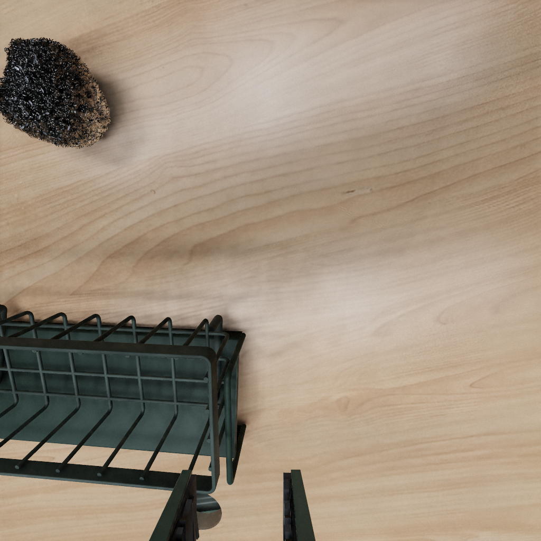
TCP to the dark bristly scourer along tool axis:
2.4 inches
gripper lateral delta to the dark grey wire basket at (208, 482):
left: 1.0 inches
pixel (378, 50) offset from fingertips:
right: 3.3 inches; up: 9.2 inches; forward: 3.5 inches
